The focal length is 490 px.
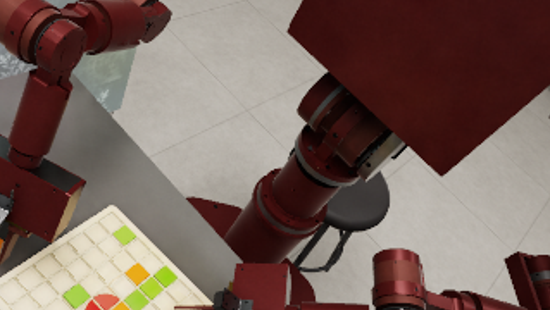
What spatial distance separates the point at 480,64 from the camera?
55.9 centimetres

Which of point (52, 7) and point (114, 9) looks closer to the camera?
point (52, 7)

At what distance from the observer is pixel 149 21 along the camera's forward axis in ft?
2.325

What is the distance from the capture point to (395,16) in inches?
23.48

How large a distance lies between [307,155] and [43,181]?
407 mm

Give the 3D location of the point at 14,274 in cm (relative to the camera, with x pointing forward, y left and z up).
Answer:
(60.2, 34.0, -15.6)

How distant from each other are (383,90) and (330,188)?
0.235 meters

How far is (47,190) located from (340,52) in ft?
1.320

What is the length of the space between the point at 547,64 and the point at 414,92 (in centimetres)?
13.8

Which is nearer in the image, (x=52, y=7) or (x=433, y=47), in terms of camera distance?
(x=52, y=7)

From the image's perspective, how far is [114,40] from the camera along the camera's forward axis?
593 mm

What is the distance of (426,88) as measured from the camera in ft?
1.987

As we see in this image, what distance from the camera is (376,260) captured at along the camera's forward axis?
2.153 feet

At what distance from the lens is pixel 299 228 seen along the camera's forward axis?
885 millimetres

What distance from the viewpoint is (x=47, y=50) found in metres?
0.461

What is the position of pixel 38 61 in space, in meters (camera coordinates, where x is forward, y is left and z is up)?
(0.471, 0.235, 0.094)

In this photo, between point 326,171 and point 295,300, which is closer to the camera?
point 326,171
